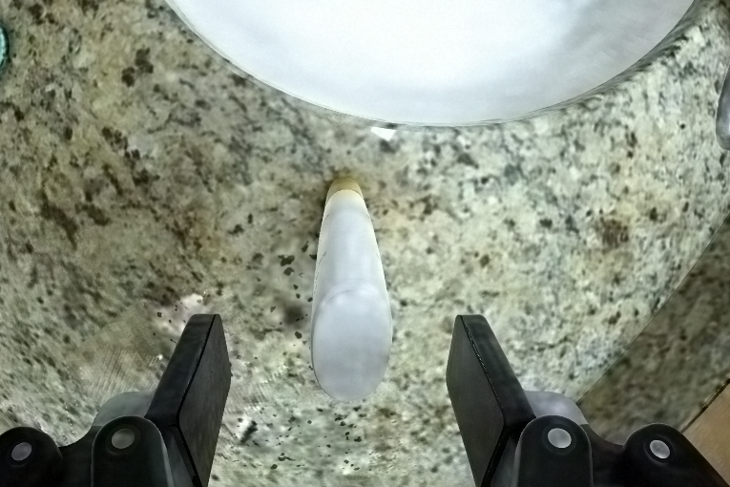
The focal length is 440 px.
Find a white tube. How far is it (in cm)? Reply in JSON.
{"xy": [343, 252], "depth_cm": 11.9}
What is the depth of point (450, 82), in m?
0.28
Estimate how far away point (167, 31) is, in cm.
17.2
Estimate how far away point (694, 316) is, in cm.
21.1
